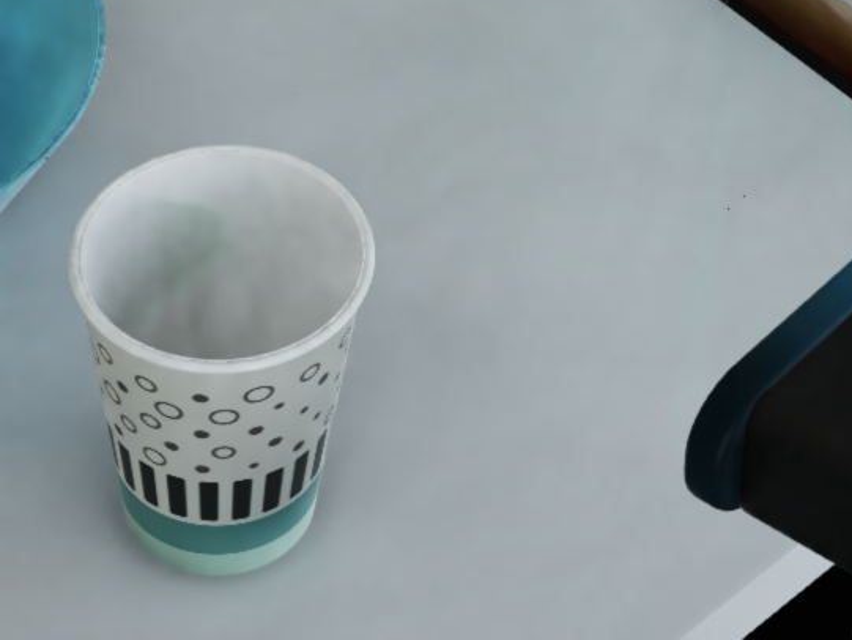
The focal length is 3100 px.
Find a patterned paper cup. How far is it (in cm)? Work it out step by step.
Position in the image: (188, 353)
Endpoints: (86, 324), (340, 388)
Span in pixels = √((340 - 86)² + (388 - 324)²) = 262 px
Actual span ≈ 7.7 cm
Distance = focal length × actual span / span in pixels = 3100 × 7.7 / 262 = 91.1 cm
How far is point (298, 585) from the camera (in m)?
0.936
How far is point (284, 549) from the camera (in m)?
0.940
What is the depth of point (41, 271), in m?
1.008
